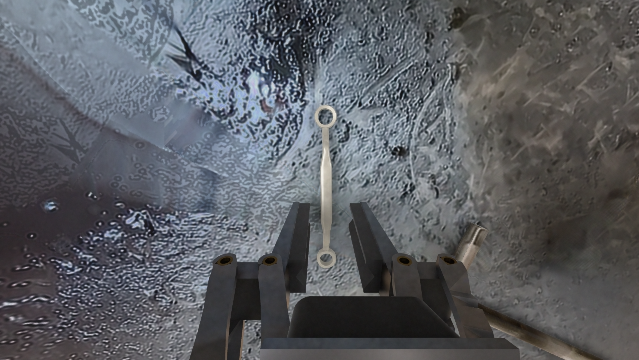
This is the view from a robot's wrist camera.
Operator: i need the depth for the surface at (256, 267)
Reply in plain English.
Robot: The camera is separated from the surface at (256, 267) by 9.8 centimeters.
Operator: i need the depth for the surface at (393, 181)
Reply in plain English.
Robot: The camera is separated from the surface at (393, 181) by 18.4 centimeters.
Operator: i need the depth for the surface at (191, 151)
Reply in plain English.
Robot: The camera is separated from the surface at (191, 151) by 17.9 centimeters.
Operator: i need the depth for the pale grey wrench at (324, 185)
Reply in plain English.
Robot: The camera is separated from the pale grey wrench at (324, 185) by 16.7 centimeters.
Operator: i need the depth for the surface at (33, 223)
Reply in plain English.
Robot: The camera is separated from the surface at (33, 223) by 18.8 centimeters.
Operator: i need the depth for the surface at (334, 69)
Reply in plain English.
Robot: The camera is separated from the surface at (334, 69) by 17.1 centimeters.
